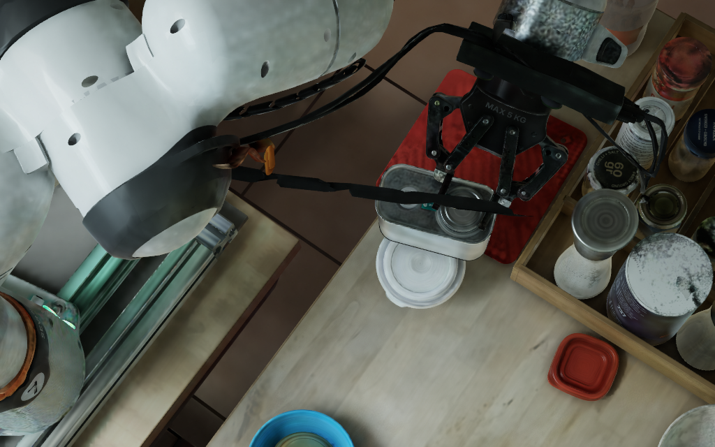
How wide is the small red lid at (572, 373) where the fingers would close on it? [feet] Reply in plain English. The width of the small red lid at (572, 373) is 0.2 feet.
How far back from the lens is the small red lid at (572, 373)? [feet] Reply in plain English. The camera is separated from the small red lid at (572, 373) by 4.5 feet.
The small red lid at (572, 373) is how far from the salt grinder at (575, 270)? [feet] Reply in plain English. In the real scene, the salt grinder at (575, 270) and the small red lid at (572, 373) are separated by 0.4 feet, point to point.
